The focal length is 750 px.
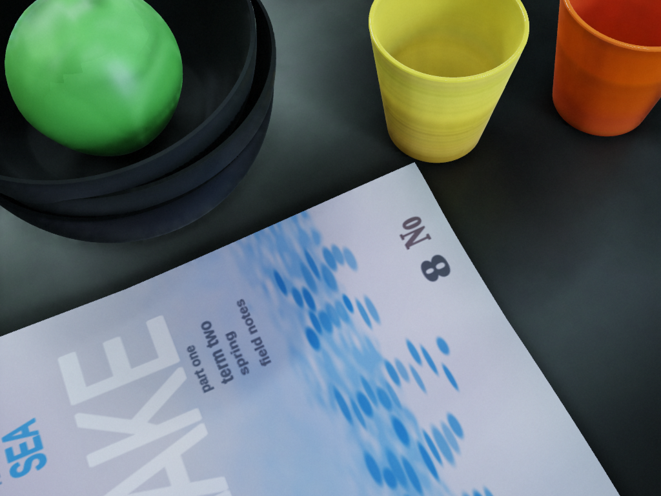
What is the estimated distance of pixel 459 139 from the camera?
401 mm

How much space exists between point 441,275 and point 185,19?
0.665ft

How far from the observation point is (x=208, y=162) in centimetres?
34.0

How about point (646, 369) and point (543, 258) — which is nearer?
point (646, 369)

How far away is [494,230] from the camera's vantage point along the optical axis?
40.4 cm

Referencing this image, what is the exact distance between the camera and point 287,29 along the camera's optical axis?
1.585 ft

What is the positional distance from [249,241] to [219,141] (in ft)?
0.218

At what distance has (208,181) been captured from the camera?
13.89 inches

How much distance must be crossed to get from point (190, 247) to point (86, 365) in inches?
3.25

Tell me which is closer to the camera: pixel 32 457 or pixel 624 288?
pixel 32 457

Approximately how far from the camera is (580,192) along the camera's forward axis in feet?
1.359

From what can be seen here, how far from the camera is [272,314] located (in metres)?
0.378

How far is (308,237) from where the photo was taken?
0.399 meters

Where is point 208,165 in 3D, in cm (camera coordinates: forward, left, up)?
(34.2, 5.6, 3.8)

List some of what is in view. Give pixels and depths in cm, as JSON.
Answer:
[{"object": "black bowl", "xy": [113, 228], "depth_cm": 35.1}, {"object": "green ball", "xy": [84, 61], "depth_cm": 32.2}]

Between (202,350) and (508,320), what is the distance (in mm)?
154

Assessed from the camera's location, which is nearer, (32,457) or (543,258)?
(32,457)

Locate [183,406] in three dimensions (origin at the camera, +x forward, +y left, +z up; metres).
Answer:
(0.353, 0.069, -0.075)
